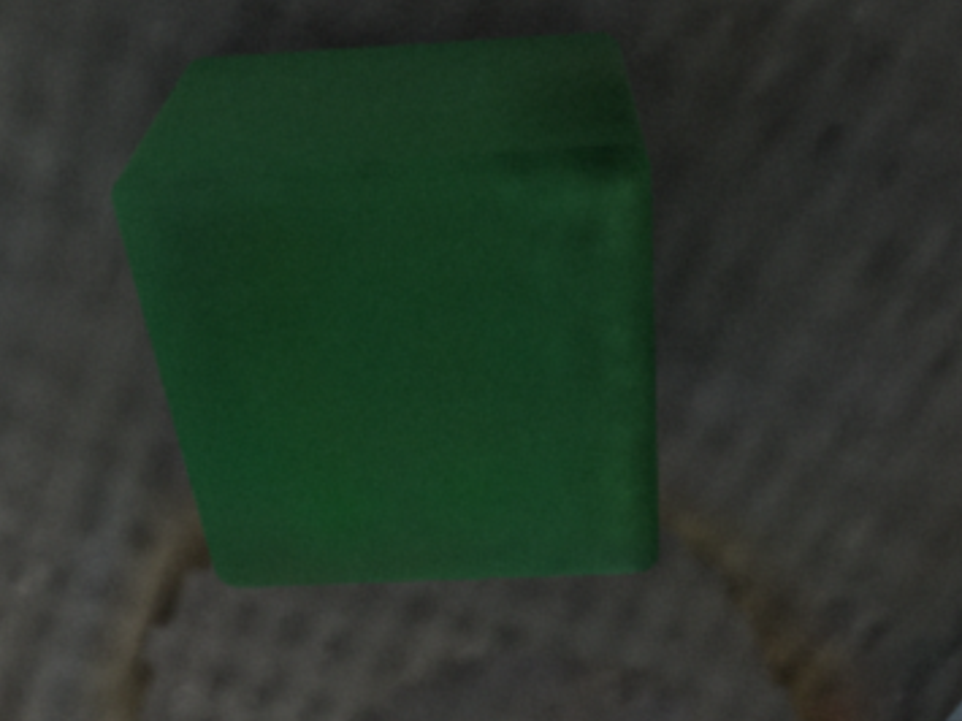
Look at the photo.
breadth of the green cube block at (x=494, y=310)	2.2 inches
